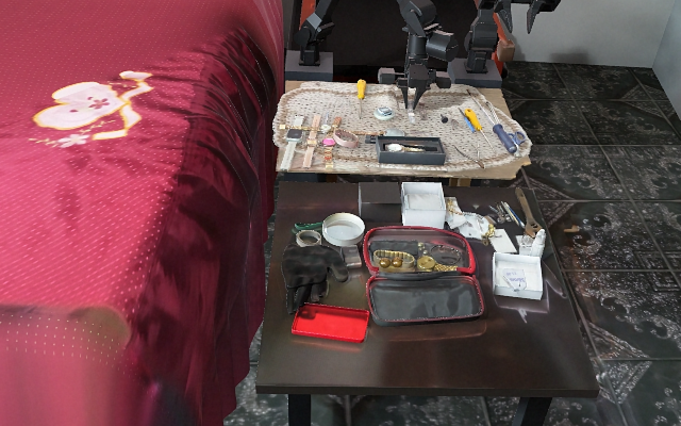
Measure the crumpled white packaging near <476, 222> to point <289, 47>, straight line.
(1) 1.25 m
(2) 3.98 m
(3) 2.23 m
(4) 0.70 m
(1) 1.25 m
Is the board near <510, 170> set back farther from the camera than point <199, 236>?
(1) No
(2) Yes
(2) Yes
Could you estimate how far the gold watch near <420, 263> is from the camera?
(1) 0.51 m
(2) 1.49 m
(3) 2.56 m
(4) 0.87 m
(2) 1.49 m
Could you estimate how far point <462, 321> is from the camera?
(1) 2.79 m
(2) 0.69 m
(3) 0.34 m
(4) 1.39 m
(4) 1.39 m
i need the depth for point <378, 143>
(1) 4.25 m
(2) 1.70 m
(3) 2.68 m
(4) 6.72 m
(2) 1.70 m
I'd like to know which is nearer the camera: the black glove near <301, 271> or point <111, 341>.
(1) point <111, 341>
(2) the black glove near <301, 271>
(1) point <111, 341>
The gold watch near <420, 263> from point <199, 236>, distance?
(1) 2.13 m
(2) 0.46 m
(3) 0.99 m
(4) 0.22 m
(2) 0.46 m
